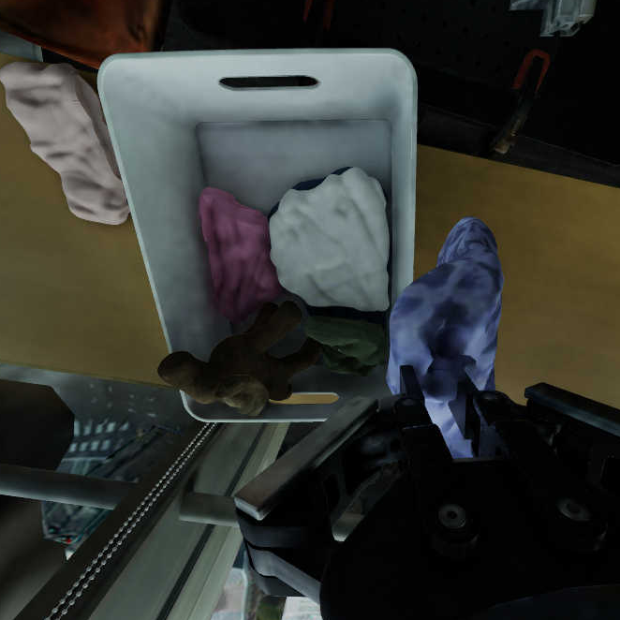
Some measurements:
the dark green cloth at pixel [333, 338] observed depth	41.9 cm.
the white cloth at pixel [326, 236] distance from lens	43.8 cm.
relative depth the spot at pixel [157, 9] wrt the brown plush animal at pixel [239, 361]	39.5 cm.
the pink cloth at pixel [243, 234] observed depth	46.1 cm.
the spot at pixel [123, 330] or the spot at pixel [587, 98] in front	The spot at pixel [587, 98].
